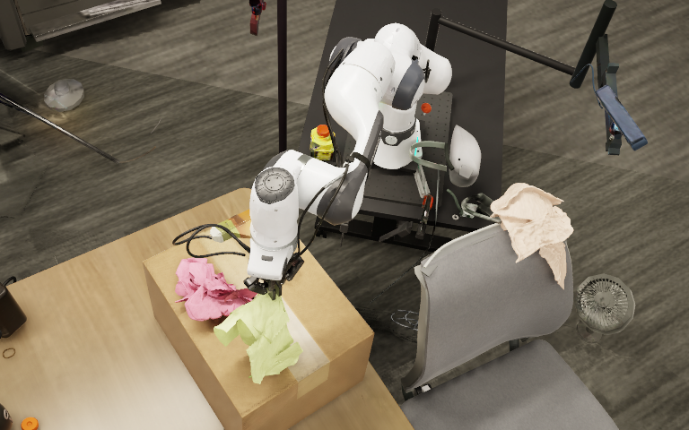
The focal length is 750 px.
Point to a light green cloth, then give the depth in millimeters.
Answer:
[250, 318], 1518 millimeters

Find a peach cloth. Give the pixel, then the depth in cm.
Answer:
(520, 210), 181.2 cm

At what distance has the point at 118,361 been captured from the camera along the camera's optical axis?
1.908 m

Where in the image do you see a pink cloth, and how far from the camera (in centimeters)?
(203, 301), 166.6 centimeters

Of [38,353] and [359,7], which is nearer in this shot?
[38,353]

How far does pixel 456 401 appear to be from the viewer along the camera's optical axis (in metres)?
2.102

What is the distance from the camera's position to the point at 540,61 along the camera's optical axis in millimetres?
2138

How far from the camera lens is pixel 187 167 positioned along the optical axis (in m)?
3.206

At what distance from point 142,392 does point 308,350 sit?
0.482 m

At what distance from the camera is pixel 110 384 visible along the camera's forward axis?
1.871 meters

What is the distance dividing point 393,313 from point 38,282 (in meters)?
1.264

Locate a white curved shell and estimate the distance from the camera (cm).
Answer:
(470, 159), 204.6 cm

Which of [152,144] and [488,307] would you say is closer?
[488,307]

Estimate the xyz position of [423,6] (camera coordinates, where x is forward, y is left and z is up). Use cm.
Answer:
(271.5, -28.8, 75.6)

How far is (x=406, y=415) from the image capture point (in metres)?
2.062

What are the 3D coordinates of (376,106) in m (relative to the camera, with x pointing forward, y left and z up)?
(1.457, -0.062, 0.212)

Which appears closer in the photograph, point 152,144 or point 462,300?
point 462,300

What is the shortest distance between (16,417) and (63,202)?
1.410 metres

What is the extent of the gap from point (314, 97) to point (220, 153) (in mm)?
983

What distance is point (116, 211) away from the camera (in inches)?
119.97

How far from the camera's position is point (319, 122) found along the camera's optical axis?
91.86 inches
